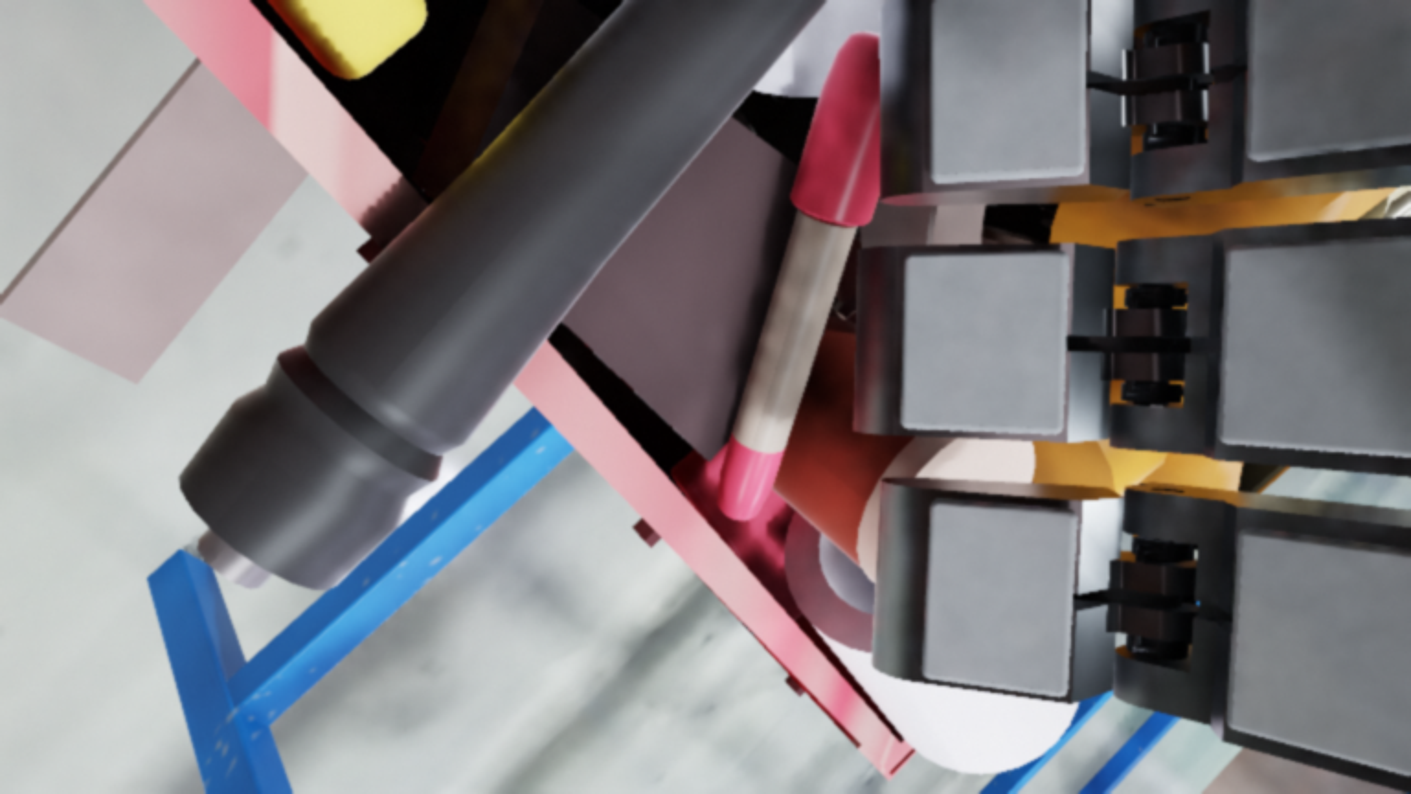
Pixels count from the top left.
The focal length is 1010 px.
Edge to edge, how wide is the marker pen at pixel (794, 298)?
1.1 cm
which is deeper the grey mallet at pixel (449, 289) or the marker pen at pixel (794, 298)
The marker pen
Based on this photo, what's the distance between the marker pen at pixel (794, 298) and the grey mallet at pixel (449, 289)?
7.9 cm
